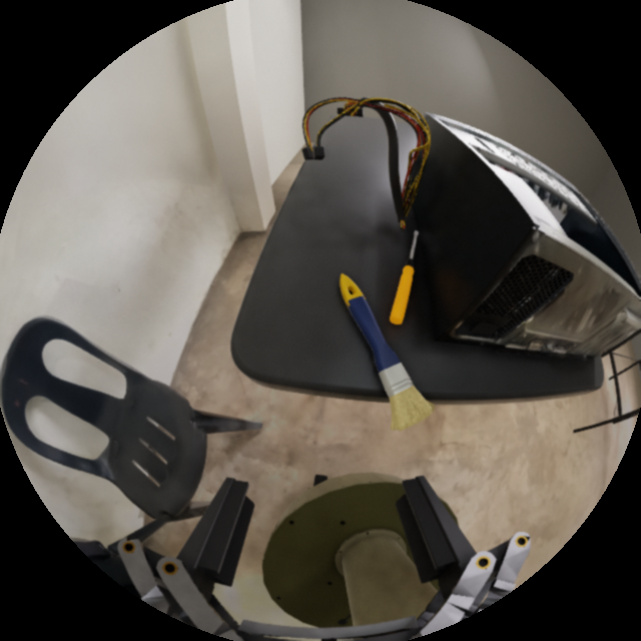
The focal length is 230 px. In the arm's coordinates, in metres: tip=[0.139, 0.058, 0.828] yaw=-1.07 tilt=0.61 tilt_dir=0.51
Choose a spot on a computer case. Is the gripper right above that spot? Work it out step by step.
Computer case: at (479, 243)
Going straight down, the gripper lands at: (322, 440)
Gap right in the picture ≈ 0.134 m
Gap up in the picture ≈ 0.160 m
Picture right, in the arm's axes = (cos(yaw), sin(yaw)) = (cos(-1.07), sin(-1.07)) = (0.480, -0.877)
Picture up, in the arm's axes = (-sin(yaw), cos(yaw)) = (0.877, 0.480)
Move = gap right * picture right + gap up * picture up = 0.134 * (0.480, -0.877) + 0.160 * (0.877, 0.480) = (0.205, -0.041) m
New position = tip + move = (0.139, 0.058) + (0.205, -0.041) = (0.344, 0.017) m
Length of the move = sqrt(0.205^2 + (-0.041)^2) = 0.209 m
Lined up (within 0.02 m)? 0.209 >= 0.02, so no
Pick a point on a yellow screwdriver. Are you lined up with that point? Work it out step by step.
Yellow screwdriver: at (397, 308)
Going straight down, the gripper lands at: (322, 440)
Gap right in the picture ≈ 0.082 m
Gap up in the picture ≈ 0.156 m
Picture right, in the arm's axes = (cos(yaw), sin(yaw)) = (cos(-1.07), sin(-1.07)) = (0.480, -0.877)
Picture up, in the arm's axes = (-sin(yaw), cos(yaw)) = (0.877, 0.480)
Move = gap right * picture right + gap up * picture up = 0.082 * (0.480, -0.877) + 0.156 * (0.877, 0.480) = (0.176, 0.003) m
New position = tip + move = (0.139, 0.058) + (0.176, 0.003) = (0.315, 0.061) m
Length of the move = sqrt(0.176^2 + 0.003^2) = 0.176 m
Lined up (within 0.02 m)? 0.176 >= 0.02, so no
